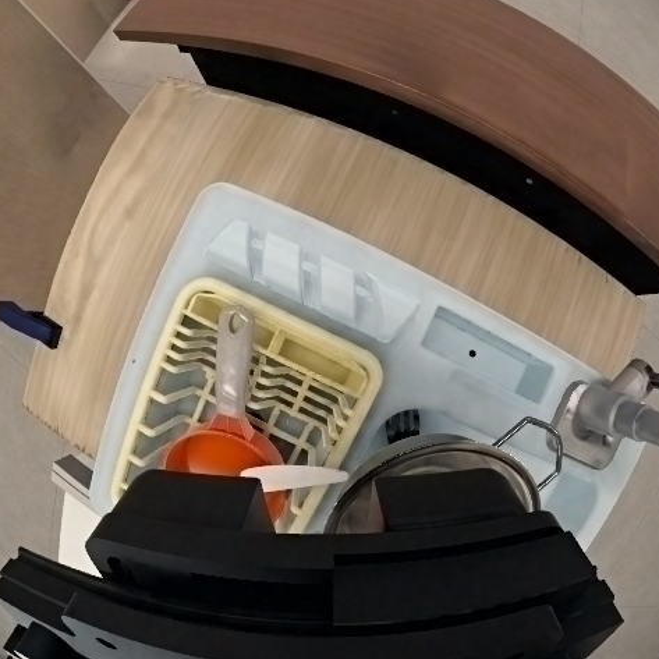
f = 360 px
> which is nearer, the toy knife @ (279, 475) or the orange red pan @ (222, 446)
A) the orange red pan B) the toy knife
B
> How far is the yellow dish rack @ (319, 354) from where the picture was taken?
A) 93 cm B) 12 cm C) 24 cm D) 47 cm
C
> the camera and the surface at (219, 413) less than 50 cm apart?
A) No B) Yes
B
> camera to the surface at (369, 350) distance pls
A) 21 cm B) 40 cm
A
